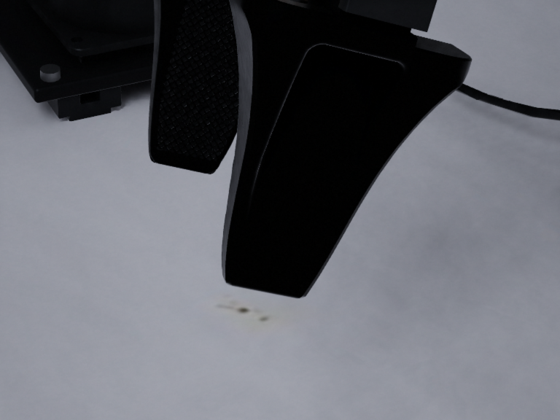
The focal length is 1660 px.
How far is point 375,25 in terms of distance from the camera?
14.36 inches

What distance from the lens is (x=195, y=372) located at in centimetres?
60.3

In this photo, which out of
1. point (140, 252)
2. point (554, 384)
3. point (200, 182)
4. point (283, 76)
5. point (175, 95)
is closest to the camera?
point (283, 76)

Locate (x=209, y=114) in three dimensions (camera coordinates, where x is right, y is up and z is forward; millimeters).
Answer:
(-21, 29, 496)

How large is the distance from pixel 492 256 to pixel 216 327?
0.121 m

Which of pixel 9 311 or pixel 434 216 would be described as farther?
pixel 434 216

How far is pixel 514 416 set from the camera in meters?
0.589

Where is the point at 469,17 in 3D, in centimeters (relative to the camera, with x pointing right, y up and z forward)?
(9.6, 9.7, 83.9)

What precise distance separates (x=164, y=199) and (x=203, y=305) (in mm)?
74

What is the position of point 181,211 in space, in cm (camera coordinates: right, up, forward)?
(-4.1, -0.1, 68.8)

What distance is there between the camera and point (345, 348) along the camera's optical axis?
0.617m

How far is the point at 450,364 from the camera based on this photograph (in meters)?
0.612

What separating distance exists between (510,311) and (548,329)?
0.017 m

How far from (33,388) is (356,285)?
0.135 metres

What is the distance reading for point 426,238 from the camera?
67.8cm

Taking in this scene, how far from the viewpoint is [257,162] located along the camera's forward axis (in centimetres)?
38.3

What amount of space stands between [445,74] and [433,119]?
383 millimetres

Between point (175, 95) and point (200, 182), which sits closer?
point (175, 95)

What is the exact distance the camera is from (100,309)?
632 millimetres

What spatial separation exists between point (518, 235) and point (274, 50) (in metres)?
0.335

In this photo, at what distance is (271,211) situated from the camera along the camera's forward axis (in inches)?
15.42

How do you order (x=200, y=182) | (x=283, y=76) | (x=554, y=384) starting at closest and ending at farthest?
(x=283, y=76), (x=554, y=384), (x=200, y=182)
